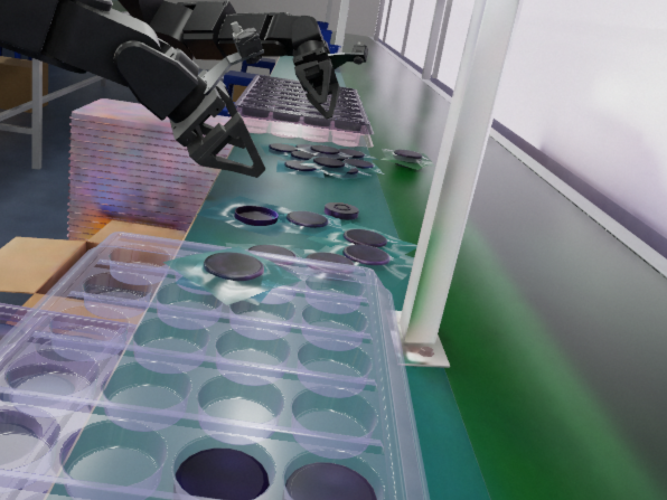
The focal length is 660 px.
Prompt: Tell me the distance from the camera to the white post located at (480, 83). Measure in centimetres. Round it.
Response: roughly 59cm

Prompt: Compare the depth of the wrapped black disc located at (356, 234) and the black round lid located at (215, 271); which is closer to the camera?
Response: the black round lid

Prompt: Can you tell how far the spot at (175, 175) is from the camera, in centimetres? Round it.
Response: roughly 217cm

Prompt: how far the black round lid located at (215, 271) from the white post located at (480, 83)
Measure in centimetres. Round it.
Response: roughly 31cm

